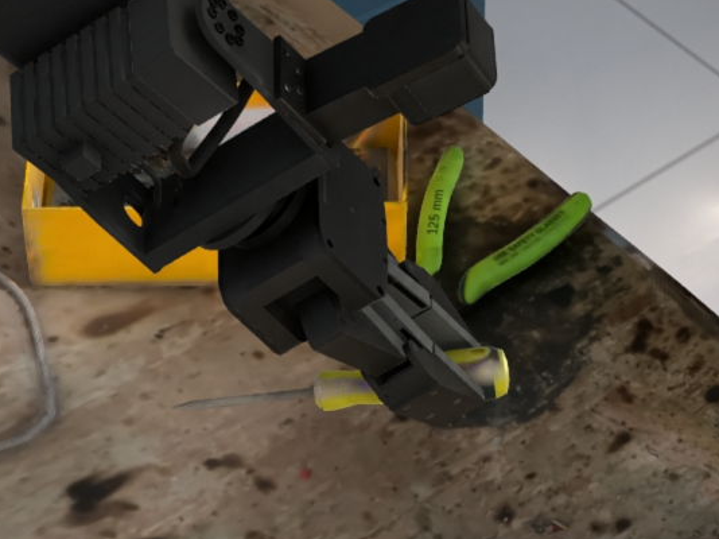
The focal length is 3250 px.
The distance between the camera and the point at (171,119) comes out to 1.30 m.
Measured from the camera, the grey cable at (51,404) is 1.52 m away.
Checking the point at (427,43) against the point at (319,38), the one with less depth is the point at (427,43).
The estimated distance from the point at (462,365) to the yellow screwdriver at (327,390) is 0.06 m.
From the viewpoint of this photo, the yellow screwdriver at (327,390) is 1.43 m away.
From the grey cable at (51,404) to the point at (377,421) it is 0.15 m.
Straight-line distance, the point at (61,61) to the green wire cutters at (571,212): 0.36 m.
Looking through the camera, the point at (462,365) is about 1.42 m away.
